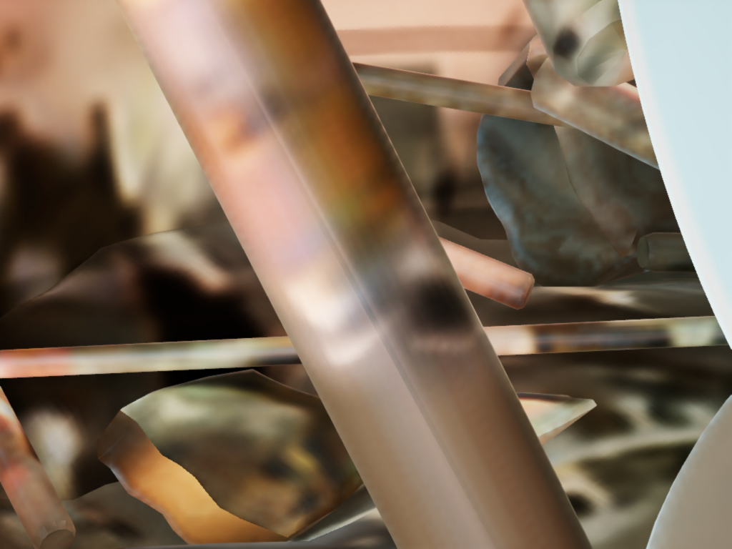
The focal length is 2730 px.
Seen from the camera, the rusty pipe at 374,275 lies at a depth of 0.54 m.
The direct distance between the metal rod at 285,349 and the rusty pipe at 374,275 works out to 0.15 m.
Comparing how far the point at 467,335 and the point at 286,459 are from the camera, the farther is the point at 286,459.
